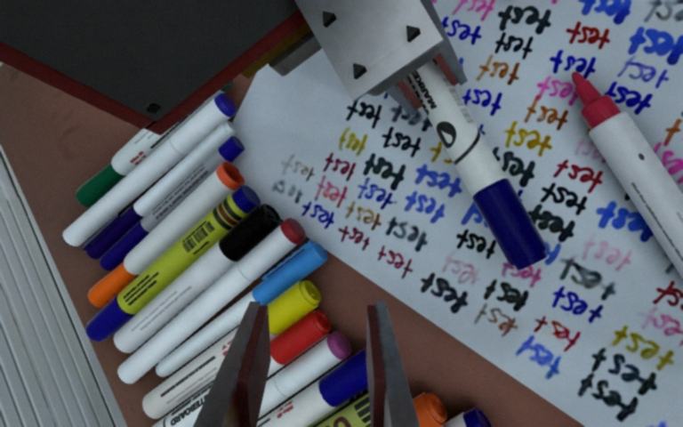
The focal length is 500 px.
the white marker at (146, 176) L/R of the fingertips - Left
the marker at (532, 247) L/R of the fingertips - Right
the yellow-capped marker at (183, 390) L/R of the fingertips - Left
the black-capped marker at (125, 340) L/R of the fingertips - Left
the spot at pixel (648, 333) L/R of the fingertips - Right
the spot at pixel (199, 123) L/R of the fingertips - Left
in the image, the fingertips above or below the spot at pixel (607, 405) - Above
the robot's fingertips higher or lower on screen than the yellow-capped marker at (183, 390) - Higher
